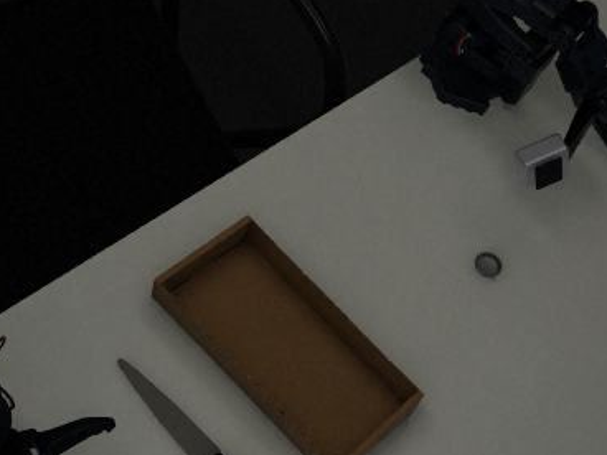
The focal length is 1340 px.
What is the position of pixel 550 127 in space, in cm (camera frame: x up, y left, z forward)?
(11.4, -28.2, 152.6)

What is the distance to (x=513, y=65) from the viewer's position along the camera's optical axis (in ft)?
4.73

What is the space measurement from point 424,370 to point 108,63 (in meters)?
0.67

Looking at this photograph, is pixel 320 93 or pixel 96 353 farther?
pixel 320 93

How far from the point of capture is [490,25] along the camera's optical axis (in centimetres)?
141.8

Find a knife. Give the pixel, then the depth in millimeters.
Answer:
(169, 419), 1249 millimeters

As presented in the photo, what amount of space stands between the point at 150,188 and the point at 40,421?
0.51 metres

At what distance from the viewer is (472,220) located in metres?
1.44

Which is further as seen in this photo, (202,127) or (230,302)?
(202,127)

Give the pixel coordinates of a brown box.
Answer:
[334, 394]

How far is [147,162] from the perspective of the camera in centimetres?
169.6

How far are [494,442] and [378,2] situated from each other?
1.41 meters

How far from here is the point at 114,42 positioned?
177.9cm

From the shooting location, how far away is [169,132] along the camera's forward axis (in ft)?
5.66

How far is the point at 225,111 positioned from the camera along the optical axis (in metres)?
2.36

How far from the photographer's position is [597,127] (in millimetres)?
1450

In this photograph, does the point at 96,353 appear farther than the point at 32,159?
No

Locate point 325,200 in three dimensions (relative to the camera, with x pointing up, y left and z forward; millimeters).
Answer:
(29, -24, 1412)

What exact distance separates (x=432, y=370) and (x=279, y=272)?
182 millimetres
